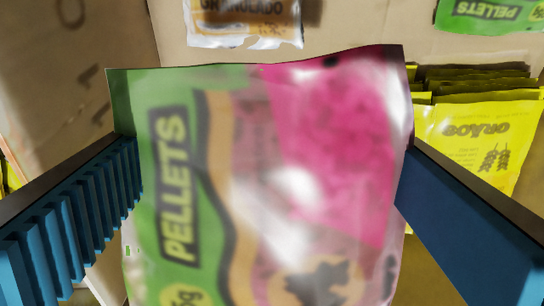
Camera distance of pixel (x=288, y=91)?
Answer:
approx. 74 mm
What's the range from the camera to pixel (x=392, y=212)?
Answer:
approx. 87 mm
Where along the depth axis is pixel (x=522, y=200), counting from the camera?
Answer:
approx. 279 mm
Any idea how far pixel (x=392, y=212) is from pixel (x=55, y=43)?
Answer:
approx. 156 mm
